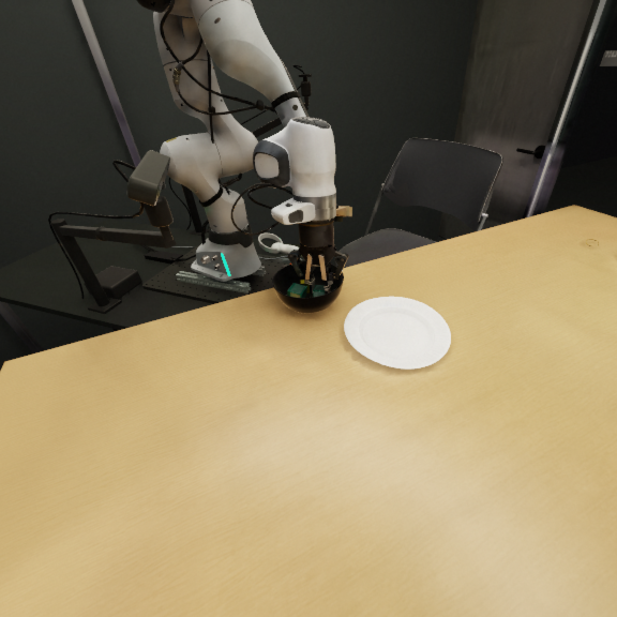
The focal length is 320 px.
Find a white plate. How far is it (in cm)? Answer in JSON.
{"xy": [377, 331], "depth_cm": 71.3}
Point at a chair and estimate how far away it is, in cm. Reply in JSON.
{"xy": [419, 172], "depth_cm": 148.5}
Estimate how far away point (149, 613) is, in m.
0.355
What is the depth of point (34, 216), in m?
1.808
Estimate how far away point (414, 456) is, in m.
0.486
